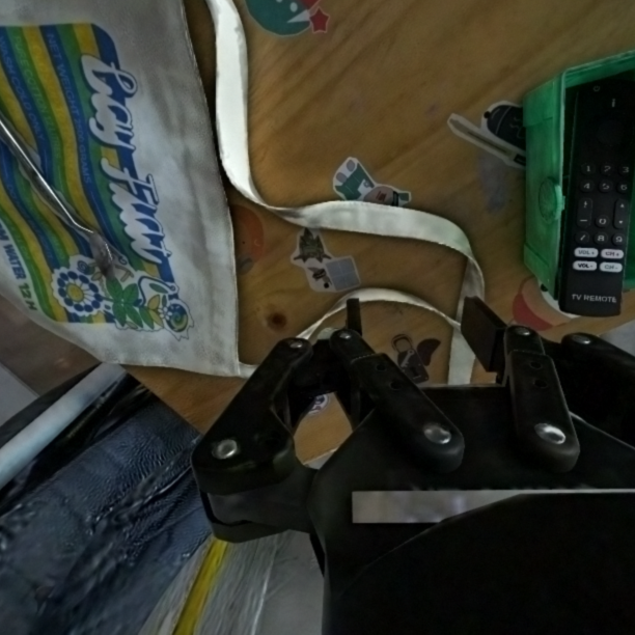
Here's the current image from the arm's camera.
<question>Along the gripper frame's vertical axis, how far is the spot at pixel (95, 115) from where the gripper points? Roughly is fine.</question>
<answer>4 inches up</answer>
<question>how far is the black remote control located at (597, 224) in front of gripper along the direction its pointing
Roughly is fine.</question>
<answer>about 2 inches</answer>
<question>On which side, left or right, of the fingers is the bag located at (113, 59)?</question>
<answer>left</answer>
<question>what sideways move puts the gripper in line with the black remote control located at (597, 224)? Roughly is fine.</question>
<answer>5 inches to the right</answer>
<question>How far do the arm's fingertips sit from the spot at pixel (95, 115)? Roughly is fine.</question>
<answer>about 11 inches</answer>
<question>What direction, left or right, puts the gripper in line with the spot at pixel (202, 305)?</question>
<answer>left</answer>
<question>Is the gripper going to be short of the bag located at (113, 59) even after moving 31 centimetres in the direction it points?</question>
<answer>no</answer>
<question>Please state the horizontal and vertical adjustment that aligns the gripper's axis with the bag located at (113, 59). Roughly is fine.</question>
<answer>8 inches to the left and 6 inches up</answer>
